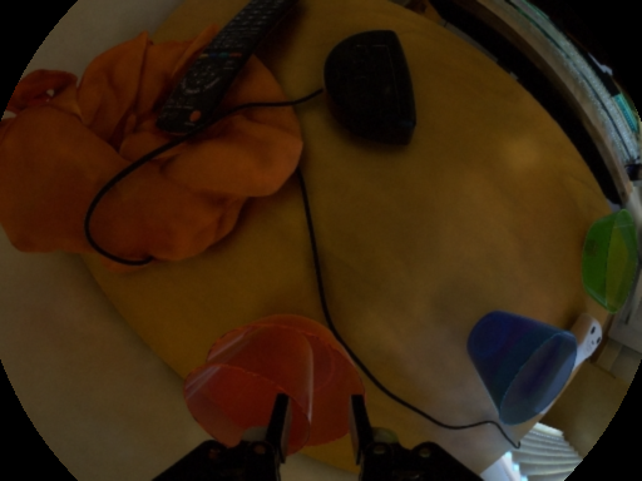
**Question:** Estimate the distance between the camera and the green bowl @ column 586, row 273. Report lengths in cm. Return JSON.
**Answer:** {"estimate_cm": 13.9}

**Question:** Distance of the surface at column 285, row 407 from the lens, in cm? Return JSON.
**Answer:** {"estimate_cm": 9.7}

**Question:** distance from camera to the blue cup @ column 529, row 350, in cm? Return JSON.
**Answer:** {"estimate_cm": 9.0}

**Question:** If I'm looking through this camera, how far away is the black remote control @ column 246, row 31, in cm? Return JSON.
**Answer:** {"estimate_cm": 13.9}

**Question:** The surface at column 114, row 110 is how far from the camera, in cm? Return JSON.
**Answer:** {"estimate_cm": 11.8}

